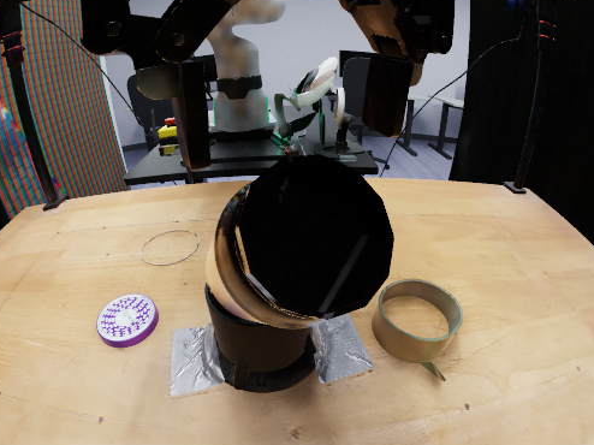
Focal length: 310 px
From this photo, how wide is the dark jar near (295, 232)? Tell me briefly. 70 mm wide.
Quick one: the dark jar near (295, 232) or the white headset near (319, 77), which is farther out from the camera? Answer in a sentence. The white headset sits farther back.
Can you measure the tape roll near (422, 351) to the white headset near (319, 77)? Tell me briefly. Close to 579 mm.
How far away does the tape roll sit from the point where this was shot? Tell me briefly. Depth: 218 mm.
